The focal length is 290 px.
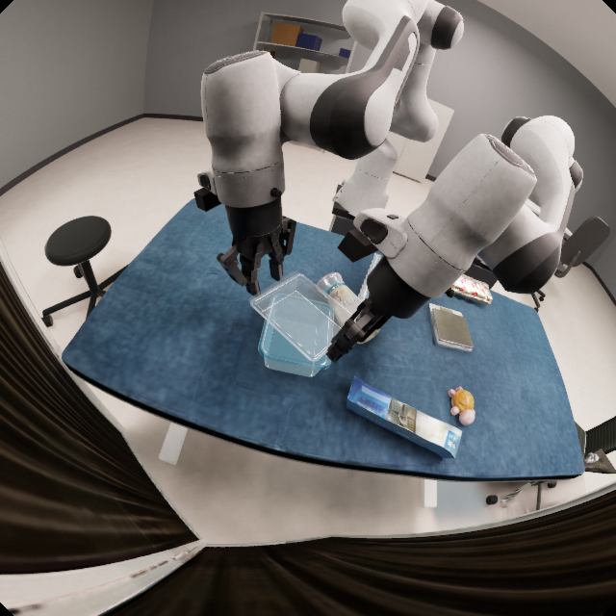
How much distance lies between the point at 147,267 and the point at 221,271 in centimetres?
16.6

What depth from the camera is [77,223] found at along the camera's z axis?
996 mm

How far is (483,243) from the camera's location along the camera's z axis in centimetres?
24.6

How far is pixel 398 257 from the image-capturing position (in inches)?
11.38

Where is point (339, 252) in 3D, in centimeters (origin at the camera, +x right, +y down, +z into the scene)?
(8.0, -14.2, 74.0)

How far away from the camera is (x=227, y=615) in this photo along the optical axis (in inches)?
5.05

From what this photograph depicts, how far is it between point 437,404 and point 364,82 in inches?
20.48

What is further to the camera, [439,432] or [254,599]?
[439,432]

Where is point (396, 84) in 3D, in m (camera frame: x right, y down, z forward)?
(0.102, -0.260, 0.261)

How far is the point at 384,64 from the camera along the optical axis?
0.237 metres

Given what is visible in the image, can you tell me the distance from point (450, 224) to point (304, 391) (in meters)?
0.333

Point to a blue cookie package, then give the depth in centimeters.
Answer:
(448, 446), 38.8 centimeters

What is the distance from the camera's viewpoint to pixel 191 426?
1.292 ft

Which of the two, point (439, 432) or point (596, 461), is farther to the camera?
point (596, 461)

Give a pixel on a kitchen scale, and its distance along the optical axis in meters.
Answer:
[452,327], 0.621 meters

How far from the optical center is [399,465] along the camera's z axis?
40.2cm

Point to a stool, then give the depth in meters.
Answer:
(71, 248), 0.894 meters

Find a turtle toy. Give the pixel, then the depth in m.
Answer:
(459, 404), 0.481 m

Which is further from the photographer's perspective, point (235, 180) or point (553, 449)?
point (553, 449)

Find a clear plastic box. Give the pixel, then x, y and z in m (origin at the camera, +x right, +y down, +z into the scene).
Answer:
(290,316), at (-0.026, 0.012, 0.436)

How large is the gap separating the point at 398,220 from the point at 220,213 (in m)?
0.578

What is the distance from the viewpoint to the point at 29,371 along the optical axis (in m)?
0.279
